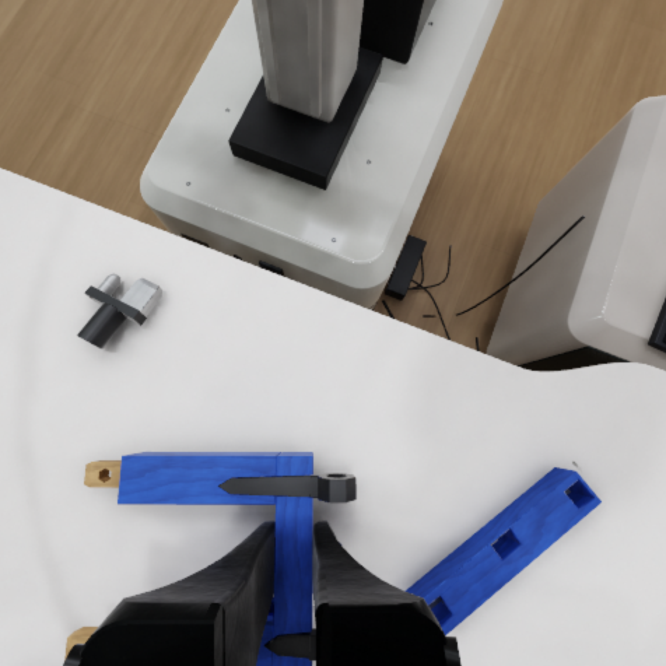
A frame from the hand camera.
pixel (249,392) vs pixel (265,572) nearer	pixel (265,572)
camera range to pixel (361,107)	24 inches
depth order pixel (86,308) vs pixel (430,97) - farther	pixel (430,97)
